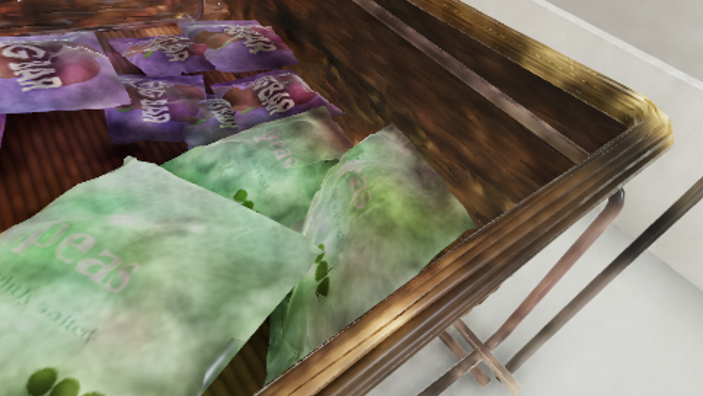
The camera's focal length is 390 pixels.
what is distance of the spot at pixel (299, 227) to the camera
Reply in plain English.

Relative to the camera, the spot at pixel (299, 227) sits at a depth of 163 mm.

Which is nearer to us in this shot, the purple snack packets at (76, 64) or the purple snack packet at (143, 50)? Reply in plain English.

Of the purple snack packets at (76, 64) and the purple snack packet at (143, 50), the one in front from the camera's view is the purple snack packets.

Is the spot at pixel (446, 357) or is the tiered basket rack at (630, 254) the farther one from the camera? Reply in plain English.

In terms of distance to the camera, between the spot at pixel (446, 357) and the tiered basket rack at (630, 254) the larger belongs to the spot at pixel (446, 357).

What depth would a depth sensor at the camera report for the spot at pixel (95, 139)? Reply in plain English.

The spot at pixel (95, 139) lies at roughly 205 mm from the camera.

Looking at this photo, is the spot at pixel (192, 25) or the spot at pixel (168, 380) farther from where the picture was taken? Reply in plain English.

When the spot at pixel (192, 25) and the spot at pixel (168, 380) are compared by camera distance, the farther is the spot at pixel (192, 25).

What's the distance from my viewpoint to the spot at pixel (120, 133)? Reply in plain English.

As far as I can tell, the spot at pixel (120, 133) is 197 mm from the camera.

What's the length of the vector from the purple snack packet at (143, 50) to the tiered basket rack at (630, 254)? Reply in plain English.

As the crow flies, the purple snack packet at (143, 50) to the tiered basket rack at (630, 254) is 276 mm.

